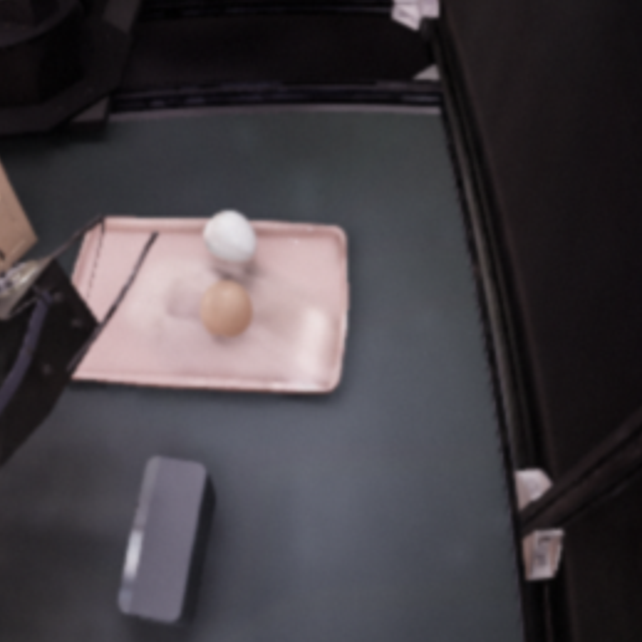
**Question:** Work out how long the grey box is.
A) 5 cm
B) 10 cm
**Answer:** B

